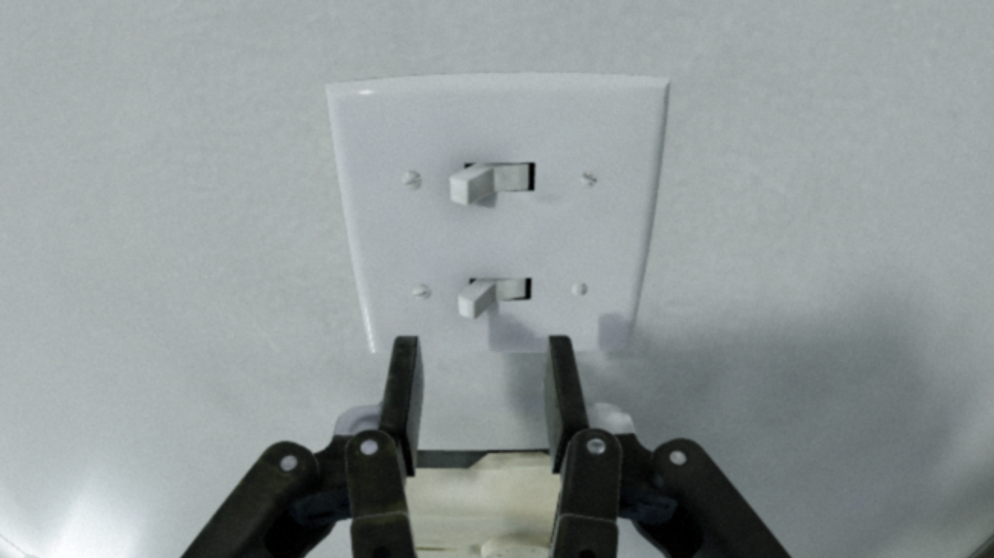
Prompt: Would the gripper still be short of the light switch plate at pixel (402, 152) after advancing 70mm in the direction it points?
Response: No.

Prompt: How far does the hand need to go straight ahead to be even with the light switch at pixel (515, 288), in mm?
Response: 41mm.

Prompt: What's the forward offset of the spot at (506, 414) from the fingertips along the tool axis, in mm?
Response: 45mm.

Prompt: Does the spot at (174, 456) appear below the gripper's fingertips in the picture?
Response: Yes.

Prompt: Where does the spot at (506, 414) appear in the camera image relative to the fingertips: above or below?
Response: Below.

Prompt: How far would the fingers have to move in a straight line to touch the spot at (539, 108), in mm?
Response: 79mm.

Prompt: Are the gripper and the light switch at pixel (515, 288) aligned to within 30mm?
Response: Yes.

